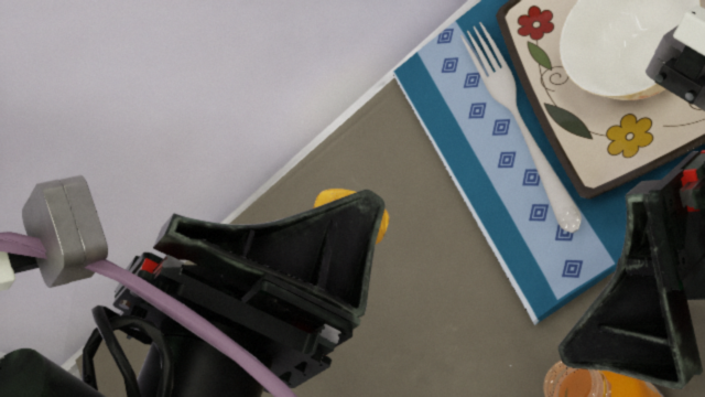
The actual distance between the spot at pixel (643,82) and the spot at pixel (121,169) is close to 477 millimetres.
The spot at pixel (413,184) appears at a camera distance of 1019 millimetres.
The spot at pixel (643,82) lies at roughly 908 millimetres from the camera.
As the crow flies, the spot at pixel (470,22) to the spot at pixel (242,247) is 557 millimetres.
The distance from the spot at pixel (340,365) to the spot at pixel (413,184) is 167 millimetres.
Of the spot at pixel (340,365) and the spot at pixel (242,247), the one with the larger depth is the spot at pixel (340,365).
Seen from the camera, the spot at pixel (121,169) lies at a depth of 1087 millimetres.
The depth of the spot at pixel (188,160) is 1115 millimetres.
